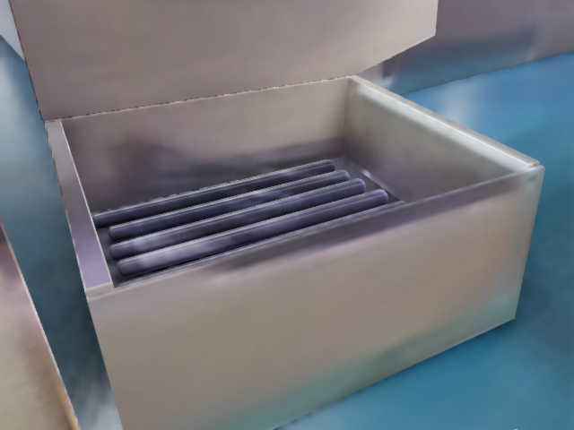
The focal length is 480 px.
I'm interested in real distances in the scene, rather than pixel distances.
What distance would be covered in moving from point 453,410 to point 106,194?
0.542 feet

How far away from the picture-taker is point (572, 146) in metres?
0.34

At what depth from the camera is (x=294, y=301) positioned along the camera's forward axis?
13.4 centimetres

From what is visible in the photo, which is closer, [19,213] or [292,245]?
[292,245]

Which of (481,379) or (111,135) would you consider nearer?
(481,379)

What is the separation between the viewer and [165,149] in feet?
0.72

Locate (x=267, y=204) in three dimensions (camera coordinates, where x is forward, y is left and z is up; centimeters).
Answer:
(21.0, 0.8, 0.5)

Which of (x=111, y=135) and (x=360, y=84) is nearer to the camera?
(x=111, y=135)

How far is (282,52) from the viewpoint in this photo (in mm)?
227

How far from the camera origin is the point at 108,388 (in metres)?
0.16

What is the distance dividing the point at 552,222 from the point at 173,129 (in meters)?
0.20

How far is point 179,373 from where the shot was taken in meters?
0.12

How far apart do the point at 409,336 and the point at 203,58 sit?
143mm

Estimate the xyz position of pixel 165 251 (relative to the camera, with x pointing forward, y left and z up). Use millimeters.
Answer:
(182, 46, -14)

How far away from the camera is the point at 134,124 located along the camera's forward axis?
0.21 meters

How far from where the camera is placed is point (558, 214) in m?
0.26

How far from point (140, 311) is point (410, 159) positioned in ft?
0.48

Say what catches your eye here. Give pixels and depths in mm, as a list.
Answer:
- dark grey rod (273, 229): 198 mm
